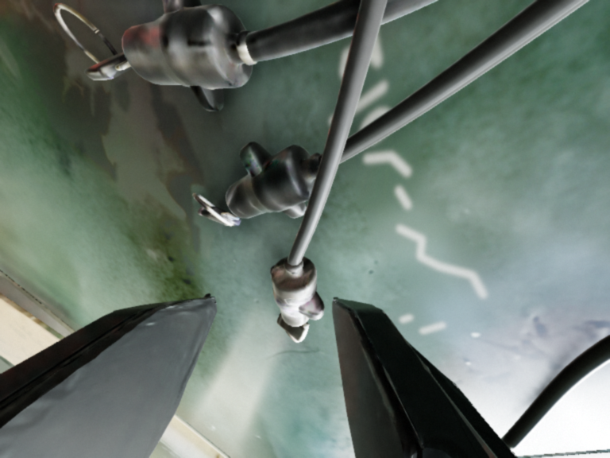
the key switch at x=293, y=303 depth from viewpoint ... 9.2 centimetres
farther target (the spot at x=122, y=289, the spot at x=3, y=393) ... The spot at x=122, y=289
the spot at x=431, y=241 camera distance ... 9.6 centimetres
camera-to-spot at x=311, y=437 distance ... 19.7 centimetres
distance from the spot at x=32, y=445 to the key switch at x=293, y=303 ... 7.6 centimetres
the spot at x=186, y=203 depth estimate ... 12.5 centimetres
